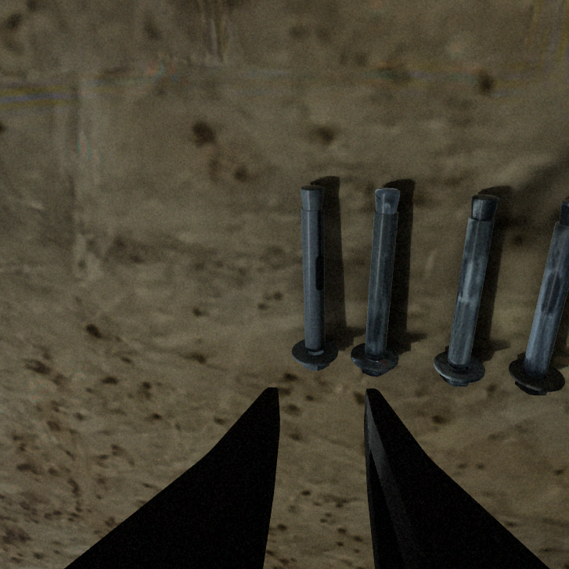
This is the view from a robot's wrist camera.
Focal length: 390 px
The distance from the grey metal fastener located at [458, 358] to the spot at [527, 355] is 3.0 centimetres.
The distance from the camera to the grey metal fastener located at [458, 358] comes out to 16.6 centimetres.
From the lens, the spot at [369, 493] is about 9.3 centimetres away.
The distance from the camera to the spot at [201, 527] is 5.4 centimetres.
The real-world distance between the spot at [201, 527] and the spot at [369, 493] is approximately 5.3 centimetres.
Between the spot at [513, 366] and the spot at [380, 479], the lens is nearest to the spot at [380, 479].
